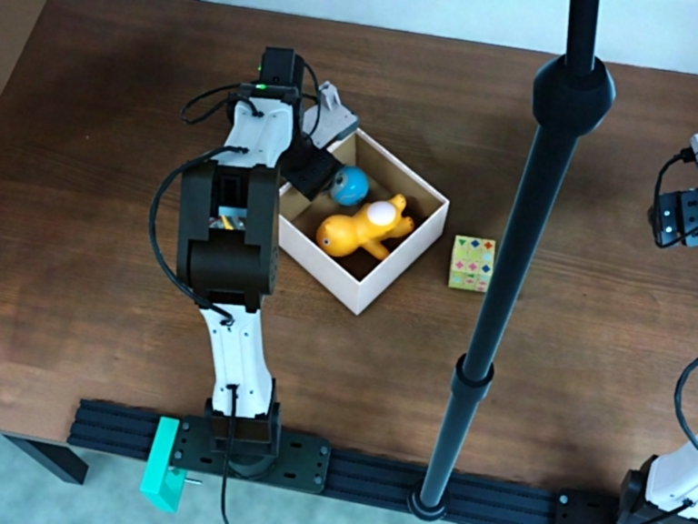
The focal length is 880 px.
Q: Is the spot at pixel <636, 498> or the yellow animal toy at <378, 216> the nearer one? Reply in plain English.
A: Of the two, the spot at pixel <636, 498> and the yellow animal toy at <378, 216>, the one nearest the camera is the spot at pixel <636, 498>.
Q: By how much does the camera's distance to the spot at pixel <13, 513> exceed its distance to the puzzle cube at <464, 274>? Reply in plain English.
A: Depth-wise, the spot at pixel <13, 513> exceeds the puzzle cube at <464, 274> by 0.63 m.
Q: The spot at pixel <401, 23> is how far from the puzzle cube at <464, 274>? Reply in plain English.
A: Straight-line distance, the puzzle cube at <464, 274> to the spot at pixel <401, 23>: 0.49 m.
